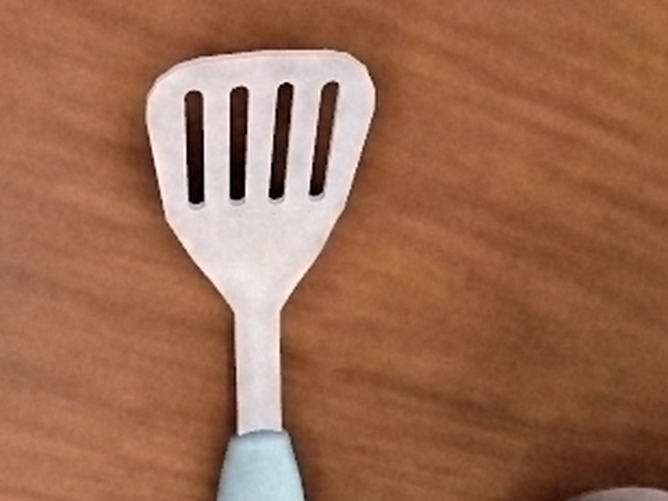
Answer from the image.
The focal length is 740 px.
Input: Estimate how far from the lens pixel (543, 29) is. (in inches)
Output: Around 5.3 in
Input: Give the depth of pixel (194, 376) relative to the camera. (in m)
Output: Around 0.140 m
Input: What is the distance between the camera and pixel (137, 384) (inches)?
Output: Around 5.5 in
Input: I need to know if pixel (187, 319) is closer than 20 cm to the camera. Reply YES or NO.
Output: YES
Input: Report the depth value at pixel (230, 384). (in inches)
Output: Around 5.6 in
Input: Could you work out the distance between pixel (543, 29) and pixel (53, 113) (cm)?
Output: Around 8.4 cm
